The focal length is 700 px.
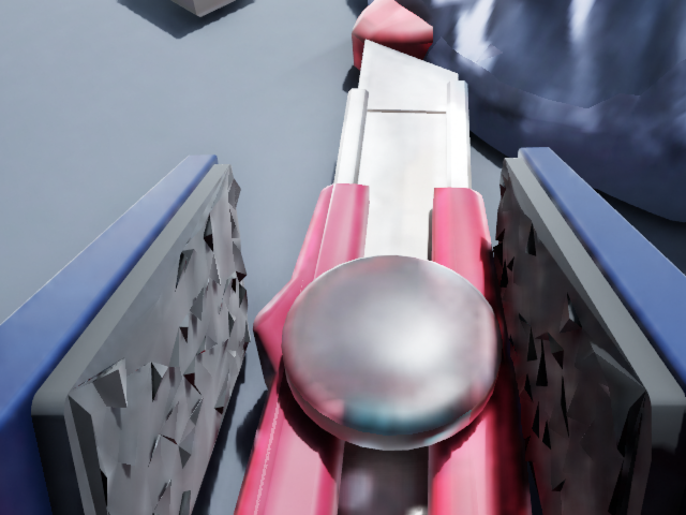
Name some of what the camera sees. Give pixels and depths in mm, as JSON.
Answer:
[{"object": "red utility knife", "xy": [368, 403], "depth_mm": 66}]

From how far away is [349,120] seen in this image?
11.1cm

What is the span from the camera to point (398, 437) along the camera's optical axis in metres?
0.07

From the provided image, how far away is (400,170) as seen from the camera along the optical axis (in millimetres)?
105

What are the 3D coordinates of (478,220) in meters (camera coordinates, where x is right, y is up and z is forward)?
(0.018, 0.005, 0.090)

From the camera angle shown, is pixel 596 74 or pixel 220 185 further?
pixel 596 74

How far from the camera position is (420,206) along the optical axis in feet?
0.33

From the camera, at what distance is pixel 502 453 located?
68 millimetres

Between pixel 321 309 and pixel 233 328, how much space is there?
0.050 ft

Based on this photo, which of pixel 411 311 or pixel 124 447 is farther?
pixel 411 311

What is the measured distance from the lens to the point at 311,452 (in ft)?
0.23

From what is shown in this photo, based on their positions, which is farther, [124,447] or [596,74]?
[596,74]

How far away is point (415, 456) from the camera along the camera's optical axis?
7.4 cm

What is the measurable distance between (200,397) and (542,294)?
0.03 meters

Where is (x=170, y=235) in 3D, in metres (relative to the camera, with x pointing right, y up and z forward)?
(-0.016, 0.002, 0.064)

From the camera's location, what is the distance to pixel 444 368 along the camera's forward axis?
0.07 meters

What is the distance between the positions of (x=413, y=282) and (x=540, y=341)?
16mm

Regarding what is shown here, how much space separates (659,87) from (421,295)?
0.185ft
